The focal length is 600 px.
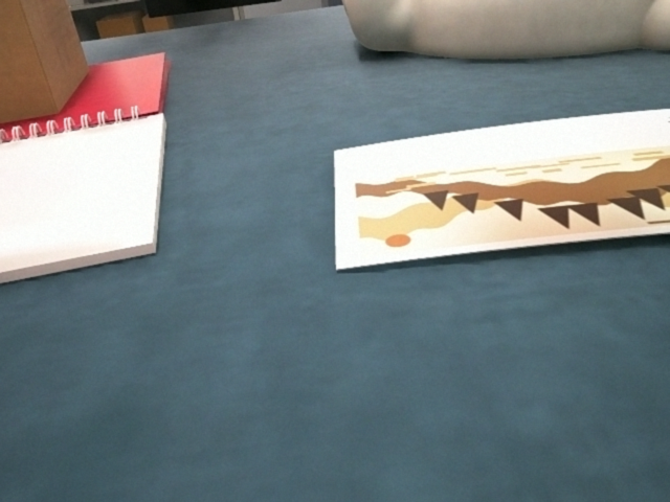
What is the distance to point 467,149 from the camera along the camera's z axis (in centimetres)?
21.1

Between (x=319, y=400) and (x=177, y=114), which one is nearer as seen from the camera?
(x=319, y=400)

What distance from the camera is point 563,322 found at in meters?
0.128

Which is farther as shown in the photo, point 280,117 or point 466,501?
point 280,117

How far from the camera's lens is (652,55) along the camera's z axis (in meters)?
0.305

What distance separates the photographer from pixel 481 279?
0.146 meters

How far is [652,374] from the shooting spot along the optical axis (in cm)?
11.1

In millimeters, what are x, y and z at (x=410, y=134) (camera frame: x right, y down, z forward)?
(31, -48, 245)

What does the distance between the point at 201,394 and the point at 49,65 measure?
267mm

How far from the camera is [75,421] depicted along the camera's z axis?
11.9 cm

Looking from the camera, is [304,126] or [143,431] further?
[304,126]

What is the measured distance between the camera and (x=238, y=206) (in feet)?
0.665

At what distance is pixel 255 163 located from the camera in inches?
9.34

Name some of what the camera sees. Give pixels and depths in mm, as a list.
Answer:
- white picture card (538,163): 193 mm

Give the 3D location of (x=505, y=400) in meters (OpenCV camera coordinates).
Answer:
(0.031, 0.028, 0.110)

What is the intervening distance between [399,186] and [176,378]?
0.318 ft

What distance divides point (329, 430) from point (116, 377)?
0.169 feet

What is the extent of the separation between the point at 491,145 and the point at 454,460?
0.137 meters
